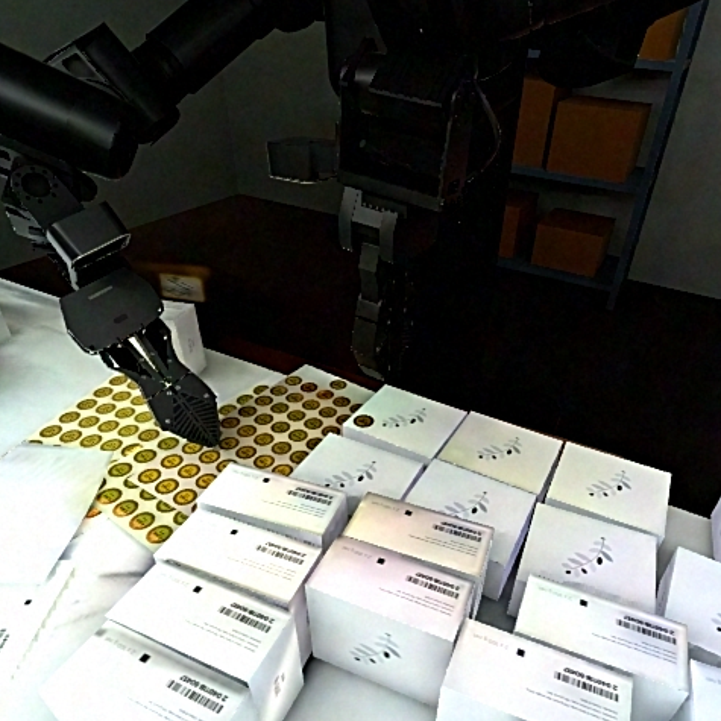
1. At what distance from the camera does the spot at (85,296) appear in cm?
52.4
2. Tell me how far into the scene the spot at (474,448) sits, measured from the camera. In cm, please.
51.9
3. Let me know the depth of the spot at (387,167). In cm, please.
47.3
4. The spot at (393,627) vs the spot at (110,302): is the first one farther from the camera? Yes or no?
no
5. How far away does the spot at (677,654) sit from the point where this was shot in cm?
29.1
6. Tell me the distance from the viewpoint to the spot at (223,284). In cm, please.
211.4
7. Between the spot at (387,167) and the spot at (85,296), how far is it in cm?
29.1
